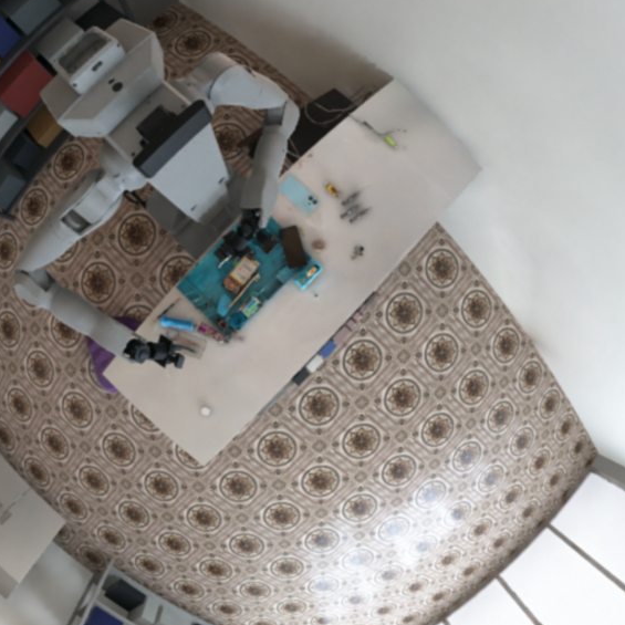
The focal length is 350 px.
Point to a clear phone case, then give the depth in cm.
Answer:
[196, 341], 131.3 cm

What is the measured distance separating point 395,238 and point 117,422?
2.063 m

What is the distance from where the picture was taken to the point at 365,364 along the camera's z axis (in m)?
2.196

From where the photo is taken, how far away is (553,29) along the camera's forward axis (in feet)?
1.935

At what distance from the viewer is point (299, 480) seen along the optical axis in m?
2.205

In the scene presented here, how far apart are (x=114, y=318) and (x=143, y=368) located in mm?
860

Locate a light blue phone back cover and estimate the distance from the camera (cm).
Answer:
[298, 196], 131.9 cm

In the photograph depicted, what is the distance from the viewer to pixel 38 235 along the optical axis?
2.324 ft

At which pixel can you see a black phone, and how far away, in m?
[291, 247], 1.317 m

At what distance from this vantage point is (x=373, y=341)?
219.0 centimetres

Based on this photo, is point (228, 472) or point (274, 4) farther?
point (228, 472)

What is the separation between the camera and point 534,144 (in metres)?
1.042

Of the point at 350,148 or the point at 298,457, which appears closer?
the point at 350,148

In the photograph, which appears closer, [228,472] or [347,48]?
[347,48]

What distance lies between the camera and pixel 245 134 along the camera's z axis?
1986 millimetres

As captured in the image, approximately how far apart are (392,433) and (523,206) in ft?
5.440

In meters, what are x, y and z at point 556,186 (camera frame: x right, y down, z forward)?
(1.002, -0.510, 1.110)

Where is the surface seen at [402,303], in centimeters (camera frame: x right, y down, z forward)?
(57.9, -5.6, 219.6)

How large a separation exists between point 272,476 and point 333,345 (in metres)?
1.297

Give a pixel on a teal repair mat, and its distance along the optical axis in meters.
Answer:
[195, 280], 1.294 meters

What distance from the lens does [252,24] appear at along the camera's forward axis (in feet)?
5.354
